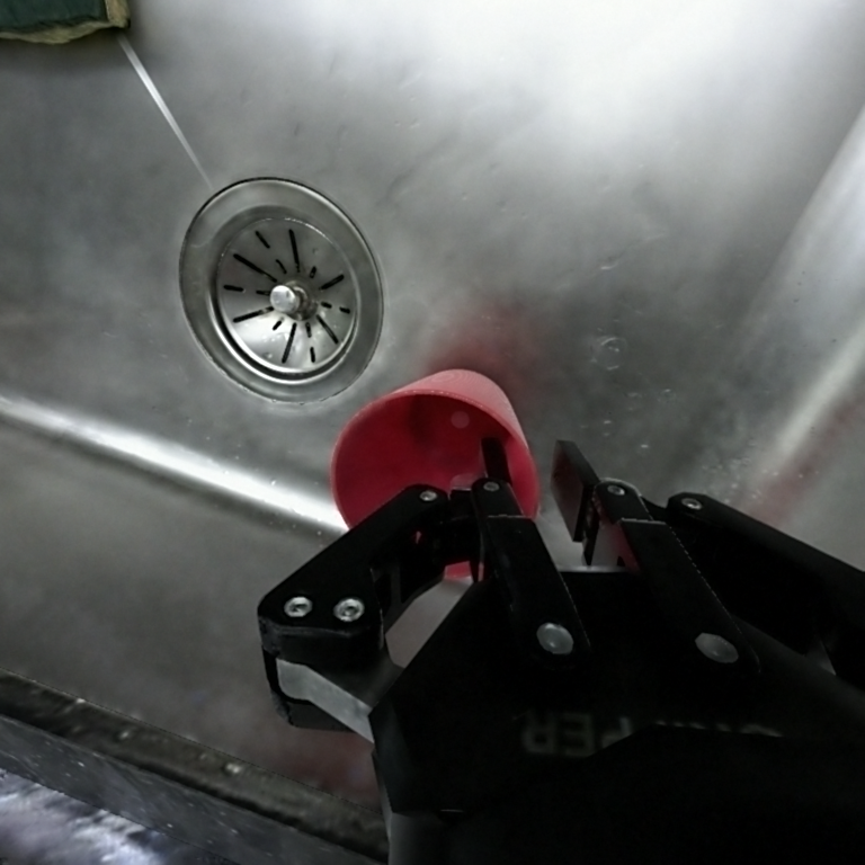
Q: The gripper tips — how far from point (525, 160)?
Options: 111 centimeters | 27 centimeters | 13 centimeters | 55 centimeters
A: 13 centimeters
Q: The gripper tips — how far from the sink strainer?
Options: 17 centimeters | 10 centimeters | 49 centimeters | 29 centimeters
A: 17 centimeters
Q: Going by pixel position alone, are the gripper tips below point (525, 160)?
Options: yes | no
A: yes
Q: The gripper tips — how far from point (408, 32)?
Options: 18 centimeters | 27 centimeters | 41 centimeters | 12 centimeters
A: 18 centimeters
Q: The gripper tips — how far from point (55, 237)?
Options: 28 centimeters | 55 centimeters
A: 28 centimeters
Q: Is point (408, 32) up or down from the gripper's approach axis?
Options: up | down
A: up
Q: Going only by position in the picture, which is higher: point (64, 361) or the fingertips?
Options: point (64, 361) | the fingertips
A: point (64, 361)
